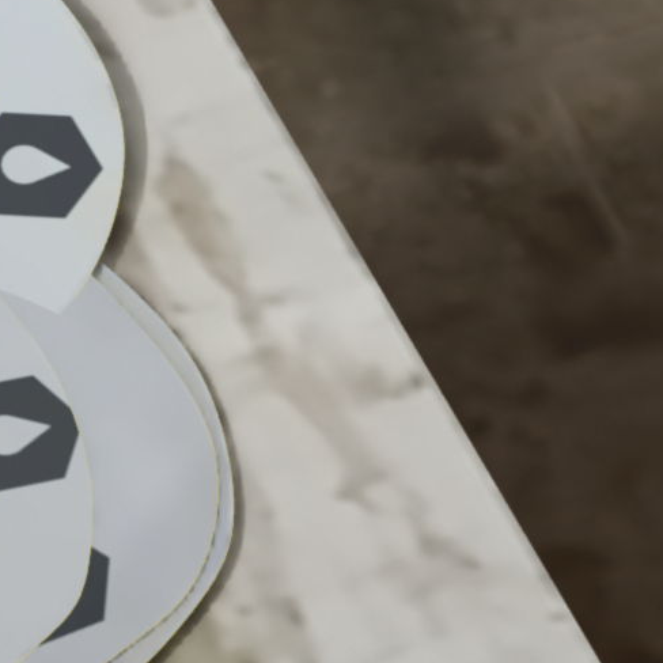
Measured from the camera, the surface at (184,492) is ninety-eight centimetres away.
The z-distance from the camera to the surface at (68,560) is ninety-seven centimetres.
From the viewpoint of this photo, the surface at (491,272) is two hundred sixteen centimetres away.
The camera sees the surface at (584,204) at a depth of two hundred eighteen centimetres.
